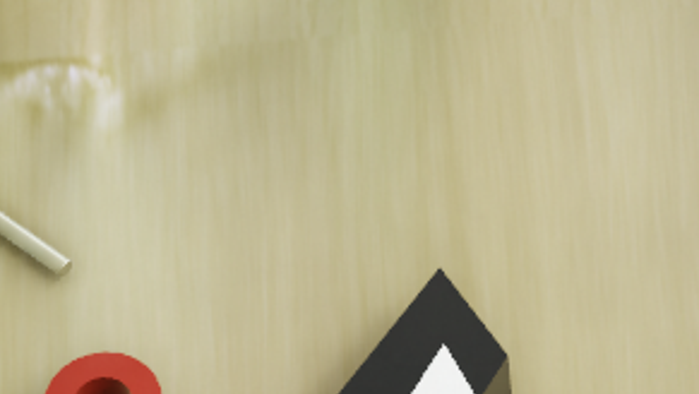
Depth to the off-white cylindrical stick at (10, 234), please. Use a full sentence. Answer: The camera sees the off-white cylindrical stick at (10, 234) at a depth of 1.86 metres.
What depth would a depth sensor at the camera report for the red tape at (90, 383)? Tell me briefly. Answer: The depth of the red tape at (90, 383) is 1.79 metres.
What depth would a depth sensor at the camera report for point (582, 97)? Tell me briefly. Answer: From the lens, point (582, 97) is about 1.89 metres away.
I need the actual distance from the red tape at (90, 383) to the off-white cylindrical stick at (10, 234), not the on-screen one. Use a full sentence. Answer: Measured in 3D, the distance from the red tape at (90, 383) to the off-white cylindrical stick at (10, 234) is 0.10 metres.
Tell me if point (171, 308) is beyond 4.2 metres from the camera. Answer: No
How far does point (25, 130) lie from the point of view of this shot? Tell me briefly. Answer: The distance from the camera to point (25, 130) is 1.90 metres.
